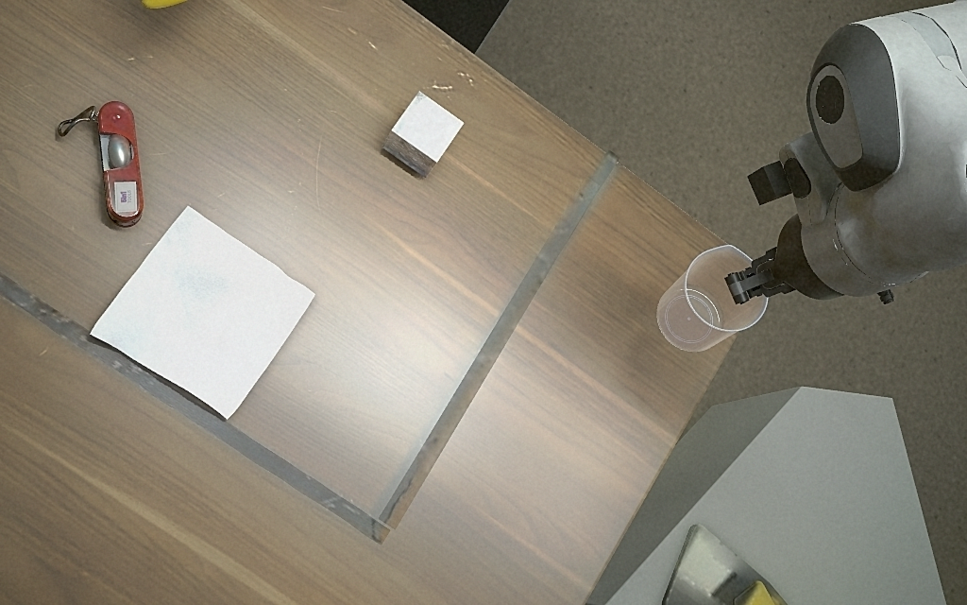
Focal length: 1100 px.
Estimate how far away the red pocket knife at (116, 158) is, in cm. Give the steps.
Real size: about 10.7 cm
Edges: (86, 108), (143, 203)
Apparent size = sqrt((143 - 86)^2 + (203 - 108)^2) = 111 px
Distance = focal length * real size / apparent size = 1100 * 10.7 / 111 = 106.0 cm
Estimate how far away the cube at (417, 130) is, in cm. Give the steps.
Real size: about 5.4 cm
Edges: (399, 118), (445, 150)
Apparent size = sqrt((445 - 399)^2 + (150 - 118)^2) = 56 px
Distance = focal length * real size / apparent size = 1100 * 5.4 / 56 = 106.1 cm
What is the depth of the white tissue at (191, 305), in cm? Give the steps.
Real size: about 14.8 cm
Edges: (138, 269), (271, 360)
Apparent size = sqrt((271 - 138)^2 + (360 - 269)^2) = 161 px
Distance = focal length * real size / apparent size = 1100 * 14.8 / 161 = 101.1 cm
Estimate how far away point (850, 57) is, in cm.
72.3
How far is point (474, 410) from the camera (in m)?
1.078
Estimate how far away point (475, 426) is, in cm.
107.5
